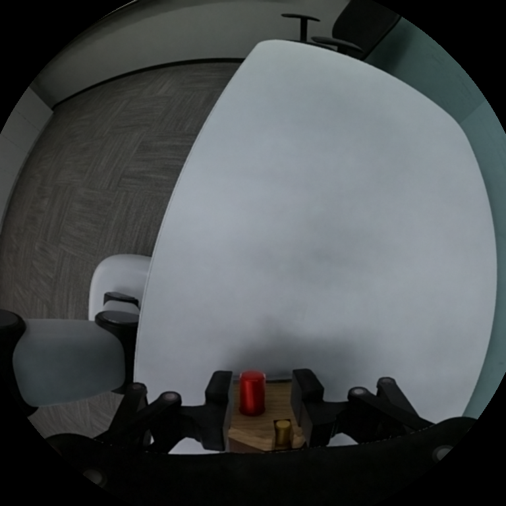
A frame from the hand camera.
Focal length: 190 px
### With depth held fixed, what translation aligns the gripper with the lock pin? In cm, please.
left: 0.6 centimeters; down: 2.2 centimeters

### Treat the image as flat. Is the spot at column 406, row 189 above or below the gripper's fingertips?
above

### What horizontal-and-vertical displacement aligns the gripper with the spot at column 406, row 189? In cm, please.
right: 18.9 centimeters; up: 15.1 centimeters

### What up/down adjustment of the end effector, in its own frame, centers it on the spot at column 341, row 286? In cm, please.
up: 3.9 centimeters

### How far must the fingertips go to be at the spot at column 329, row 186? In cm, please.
about 18.1 centimeters

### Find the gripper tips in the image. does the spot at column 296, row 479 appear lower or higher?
lower

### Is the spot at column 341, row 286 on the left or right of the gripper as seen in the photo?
right

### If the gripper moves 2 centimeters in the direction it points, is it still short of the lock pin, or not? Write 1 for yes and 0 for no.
1

